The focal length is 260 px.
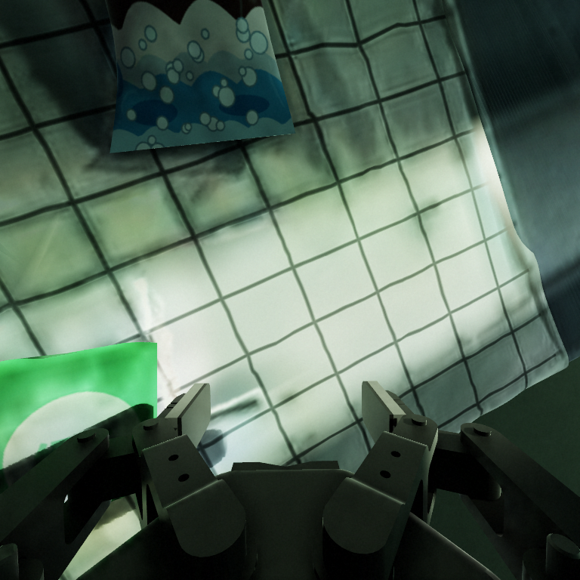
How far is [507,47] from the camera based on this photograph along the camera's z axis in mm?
192

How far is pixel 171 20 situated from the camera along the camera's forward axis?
0.120m

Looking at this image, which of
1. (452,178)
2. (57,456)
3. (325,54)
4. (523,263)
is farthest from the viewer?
(523,263)

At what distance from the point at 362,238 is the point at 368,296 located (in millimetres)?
39

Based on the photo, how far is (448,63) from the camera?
0.180 metres

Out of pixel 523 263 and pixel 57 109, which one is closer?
pixel 57 109

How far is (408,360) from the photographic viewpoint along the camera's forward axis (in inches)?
7.36

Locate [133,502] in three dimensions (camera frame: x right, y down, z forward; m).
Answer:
(-0.090, 0.122, 0.151)

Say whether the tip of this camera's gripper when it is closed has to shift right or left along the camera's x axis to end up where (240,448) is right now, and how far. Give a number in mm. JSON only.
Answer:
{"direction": "left", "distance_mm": 29}

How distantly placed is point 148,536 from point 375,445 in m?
0.058

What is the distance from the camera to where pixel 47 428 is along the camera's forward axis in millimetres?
133

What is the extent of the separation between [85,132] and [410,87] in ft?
0.644

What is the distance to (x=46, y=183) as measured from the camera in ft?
0.433

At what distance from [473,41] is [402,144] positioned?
3.77 inches

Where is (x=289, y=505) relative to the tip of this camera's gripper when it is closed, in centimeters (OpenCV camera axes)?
(0.2, -0.7, -8.2)

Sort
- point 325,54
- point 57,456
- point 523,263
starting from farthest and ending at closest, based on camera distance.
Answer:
point 523,263 → point 325,54 → point 57,456

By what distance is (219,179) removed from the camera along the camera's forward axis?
15.0 cm

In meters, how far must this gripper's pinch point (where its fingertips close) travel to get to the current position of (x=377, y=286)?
0.093

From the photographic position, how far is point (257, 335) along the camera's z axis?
16.3cm

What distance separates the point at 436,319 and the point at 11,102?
0.896ft

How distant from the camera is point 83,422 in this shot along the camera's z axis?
137 mm

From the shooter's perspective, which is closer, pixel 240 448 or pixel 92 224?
pixel 92 224

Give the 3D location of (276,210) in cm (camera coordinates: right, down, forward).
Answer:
(-0.8, -4.8, 15.9)

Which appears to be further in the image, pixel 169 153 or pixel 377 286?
pixel 377 286

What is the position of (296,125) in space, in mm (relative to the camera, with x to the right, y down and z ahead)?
(4, -99, 158)

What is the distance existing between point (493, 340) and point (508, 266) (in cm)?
5.8

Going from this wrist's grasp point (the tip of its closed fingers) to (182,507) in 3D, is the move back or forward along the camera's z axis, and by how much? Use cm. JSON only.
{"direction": "back", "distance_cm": 9.2}
